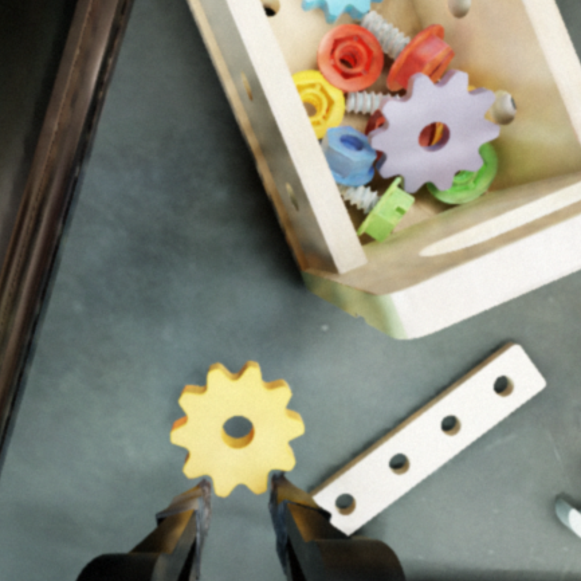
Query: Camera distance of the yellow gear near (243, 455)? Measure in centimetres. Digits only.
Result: 15.9
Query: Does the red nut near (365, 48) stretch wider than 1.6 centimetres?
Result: yes
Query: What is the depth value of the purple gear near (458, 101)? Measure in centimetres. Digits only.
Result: 16.7
